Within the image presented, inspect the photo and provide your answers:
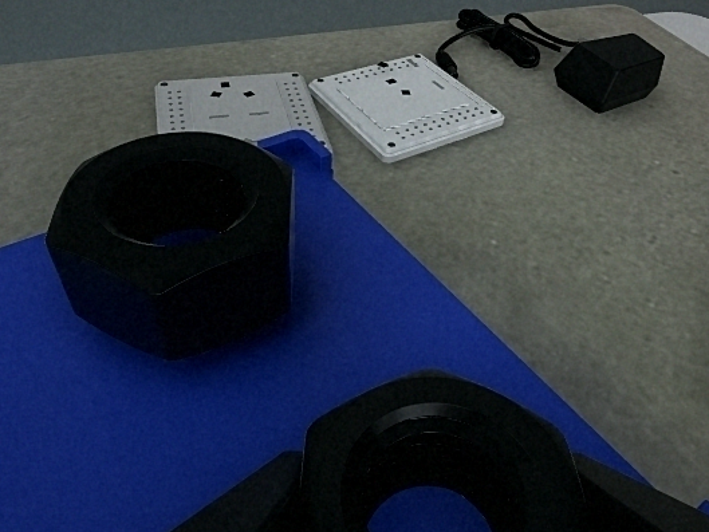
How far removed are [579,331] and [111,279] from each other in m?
0.18

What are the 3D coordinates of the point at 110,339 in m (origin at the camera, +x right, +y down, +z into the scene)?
(-0.062, 0.019, 0.161)

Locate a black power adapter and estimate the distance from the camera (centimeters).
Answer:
[611, 62], 35.0 centimeters

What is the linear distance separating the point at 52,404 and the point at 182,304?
4.2 cm

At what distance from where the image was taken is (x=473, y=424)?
0.324 ft

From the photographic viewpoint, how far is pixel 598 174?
1.061 ft

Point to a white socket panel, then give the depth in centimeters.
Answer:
(379, 117), 33.5 centimeters

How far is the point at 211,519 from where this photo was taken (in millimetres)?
76

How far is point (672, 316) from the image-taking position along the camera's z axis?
0.835 ft

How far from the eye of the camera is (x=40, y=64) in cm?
37.2

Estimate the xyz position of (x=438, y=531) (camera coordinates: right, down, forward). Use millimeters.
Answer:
(18, 56, 130)

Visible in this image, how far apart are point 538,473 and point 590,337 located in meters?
0.17

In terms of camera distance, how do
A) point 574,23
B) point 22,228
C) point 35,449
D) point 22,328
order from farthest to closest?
point 574,23 → point 22,228 → point 22,328 → point 35,449

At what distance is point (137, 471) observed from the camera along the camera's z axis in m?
0.14

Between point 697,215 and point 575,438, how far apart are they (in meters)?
0.21

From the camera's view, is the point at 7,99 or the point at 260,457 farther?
the point at 7,99

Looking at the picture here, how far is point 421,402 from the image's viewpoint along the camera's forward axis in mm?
100

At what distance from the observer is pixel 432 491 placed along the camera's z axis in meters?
0.14

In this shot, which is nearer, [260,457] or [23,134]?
[260,457]
